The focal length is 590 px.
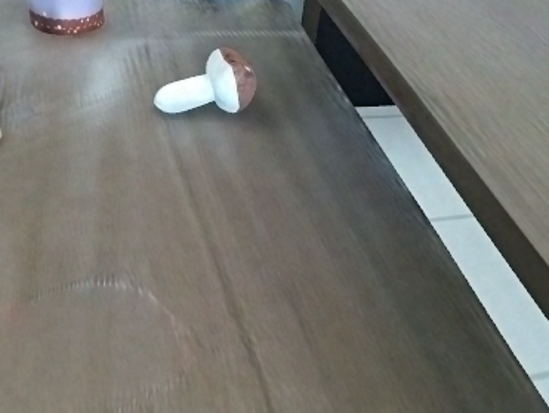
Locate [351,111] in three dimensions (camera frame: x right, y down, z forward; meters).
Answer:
(0.068, -0.082, 0.517)

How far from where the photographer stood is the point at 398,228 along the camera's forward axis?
40.5cm

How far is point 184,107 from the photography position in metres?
0.475

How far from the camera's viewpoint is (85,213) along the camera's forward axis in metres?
0.384

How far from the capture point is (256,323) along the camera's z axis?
0.330 m

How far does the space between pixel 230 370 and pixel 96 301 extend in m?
0.087

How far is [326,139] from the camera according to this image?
479mm

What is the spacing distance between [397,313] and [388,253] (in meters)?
0.050

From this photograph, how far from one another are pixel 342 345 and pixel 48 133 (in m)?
0.270

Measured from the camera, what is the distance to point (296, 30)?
63.0 cm

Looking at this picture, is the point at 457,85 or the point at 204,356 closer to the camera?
the point at 457,85

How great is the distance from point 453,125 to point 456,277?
6.20 inches

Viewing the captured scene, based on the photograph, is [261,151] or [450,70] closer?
[450,70]

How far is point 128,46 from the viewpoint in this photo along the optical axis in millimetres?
560

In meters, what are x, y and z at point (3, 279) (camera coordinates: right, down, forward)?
(-0.151, 0.041, 0.337)

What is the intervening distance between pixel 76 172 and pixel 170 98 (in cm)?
9.7

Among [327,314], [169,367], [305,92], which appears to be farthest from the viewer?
[305,92]

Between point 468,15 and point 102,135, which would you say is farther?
point 102,135

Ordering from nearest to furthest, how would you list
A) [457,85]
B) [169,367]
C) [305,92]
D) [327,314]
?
[457,85] → [169,367] → [327,314] → [305,92]

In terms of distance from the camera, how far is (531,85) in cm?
28.2

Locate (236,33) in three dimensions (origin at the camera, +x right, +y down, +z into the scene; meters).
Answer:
(-0.038, -0.174, 0.608)

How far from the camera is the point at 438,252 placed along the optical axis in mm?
390

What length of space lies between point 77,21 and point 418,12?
1.134ft
